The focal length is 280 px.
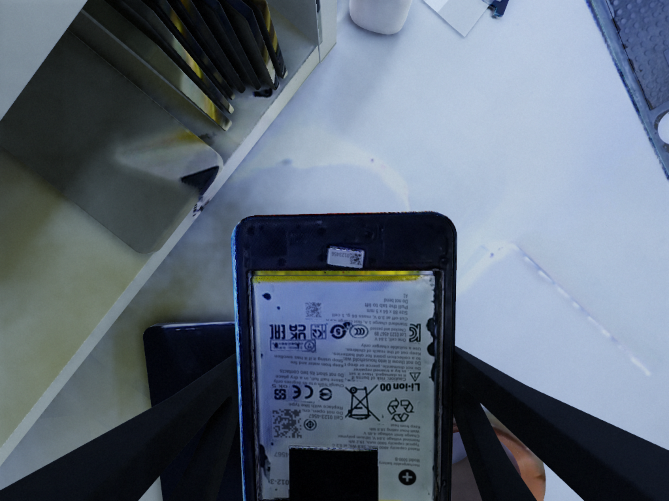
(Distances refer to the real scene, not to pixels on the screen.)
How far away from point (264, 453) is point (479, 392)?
7.8 centimetres

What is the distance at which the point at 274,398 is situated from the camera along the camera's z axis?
3.96 inches

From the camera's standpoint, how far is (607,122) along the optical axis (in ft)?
0.577

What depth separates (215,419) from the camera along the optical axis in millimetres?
92

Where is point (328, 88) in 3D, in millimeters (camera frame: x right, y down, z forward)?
(-4, -101, 174)

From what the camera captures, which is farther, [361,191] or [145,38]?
[361,191]

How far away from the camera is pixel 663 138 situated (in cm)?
17.7

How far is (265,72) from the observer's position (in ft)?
0.461

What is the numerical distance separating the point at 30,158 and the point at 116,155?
0.047m

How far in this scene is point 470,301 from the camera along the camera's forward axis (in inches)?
7.24

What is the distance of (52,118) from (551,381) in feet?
1.120

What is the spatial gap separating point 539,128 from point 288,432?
0.716 ft

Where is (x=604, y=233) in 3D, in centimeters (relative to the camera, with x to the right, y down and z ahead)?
(17.5, -1.1, 18.1)

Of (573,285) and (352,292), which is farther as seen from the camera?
(573,285)

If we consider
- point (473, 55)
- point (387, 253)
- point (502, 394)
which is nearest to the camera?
point (502, 394)

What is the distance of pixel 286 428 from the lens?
4.00 inches

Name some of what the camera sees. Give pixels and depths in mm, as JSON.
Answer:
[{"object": "open phone", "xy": [313, 426], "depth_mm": 101}]

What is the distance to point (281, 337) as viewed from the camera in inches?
3.89
